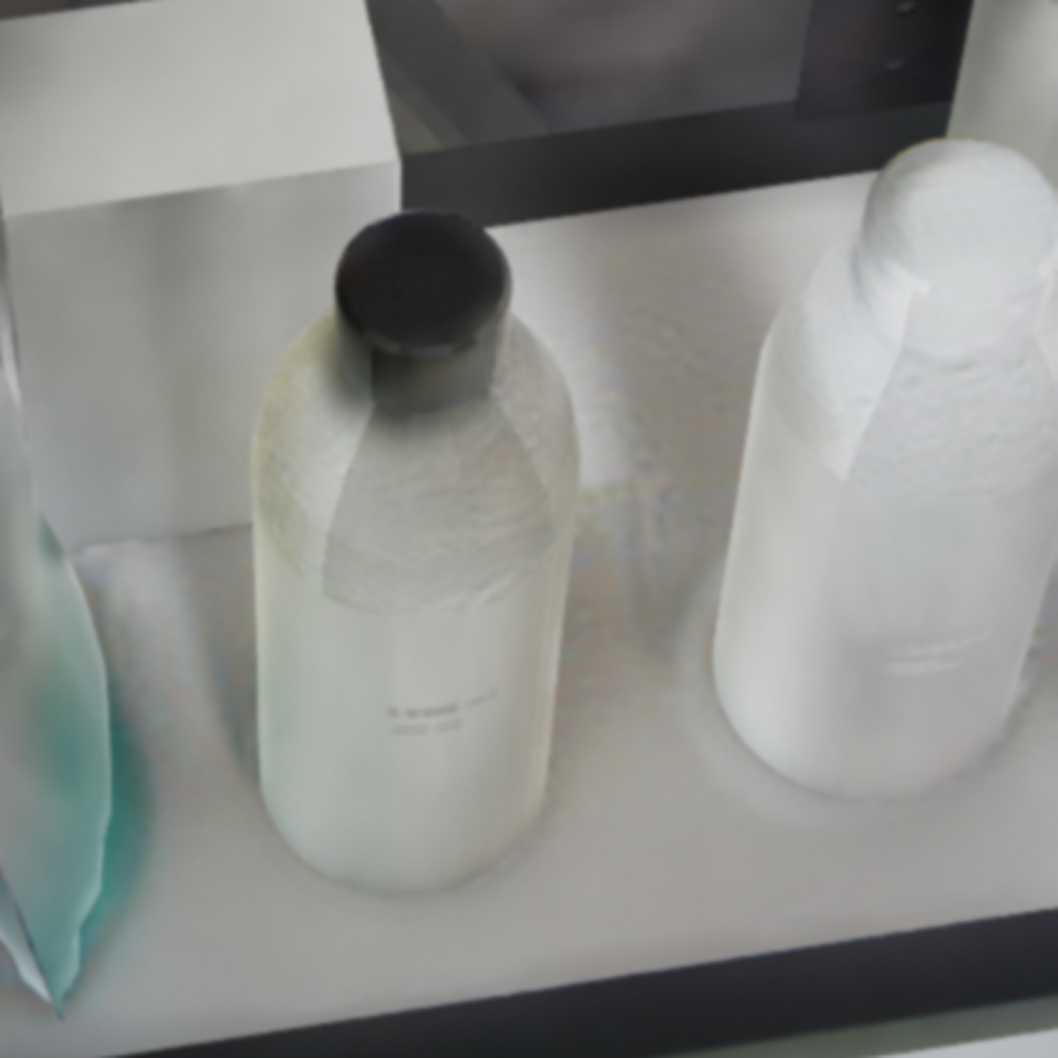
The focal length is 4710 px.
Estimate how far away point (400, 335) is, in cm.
109.4
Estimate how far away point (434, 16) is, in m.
1.840
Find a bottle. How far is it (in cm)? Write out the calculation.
Pixel: (362, 729)
Edge pixels: (255, 596), (564, 609)
Size in the image = √((564 − 255)² + (609 − 596)²) = 309 px
True size ≈ 7.9 cm
Depth = focal length × true size ÷ size in the image = 4710 × 7.9 ÷ 309 = 120.4 cm
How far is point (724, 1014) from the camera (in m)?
1.285
